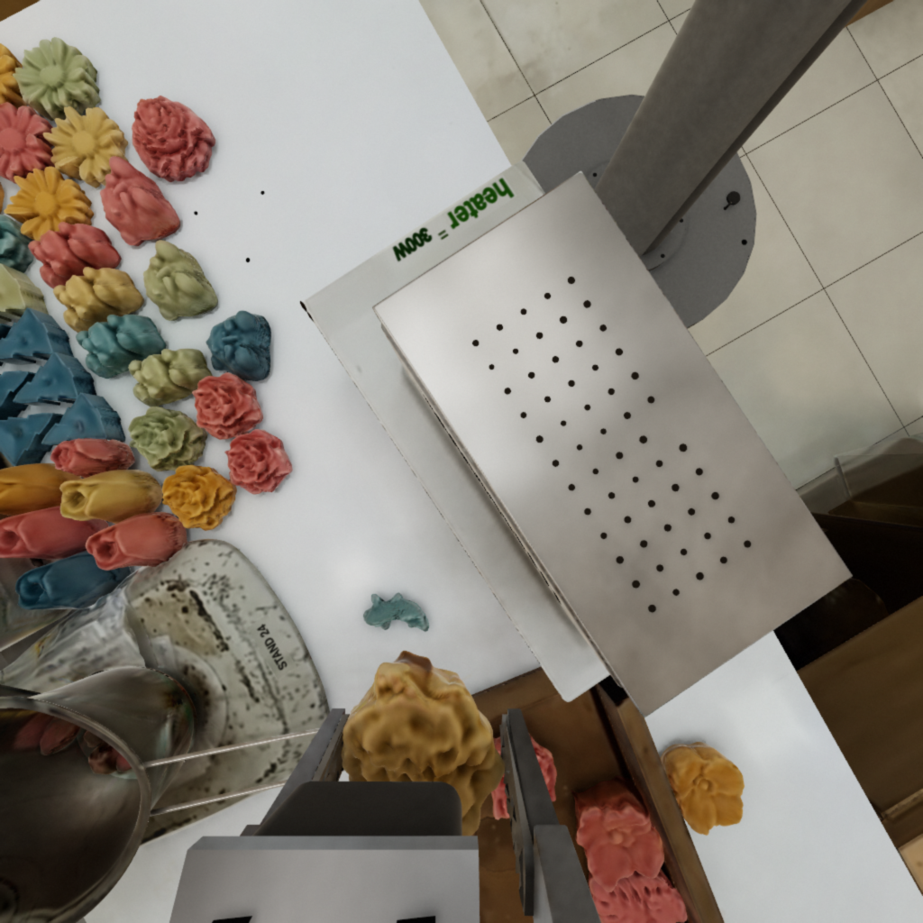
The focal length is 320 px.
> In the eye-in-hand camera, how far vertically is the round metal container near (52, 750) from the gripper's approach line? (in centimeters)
9.5cm down
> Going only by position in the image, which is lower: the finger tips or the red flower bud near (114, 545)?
the finger tips
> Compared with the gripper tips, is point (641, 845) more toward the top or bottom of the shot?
bottom
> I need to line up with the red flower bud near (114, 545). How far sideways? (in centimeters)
22.3cm left
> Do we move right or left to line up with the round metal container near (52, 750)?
left
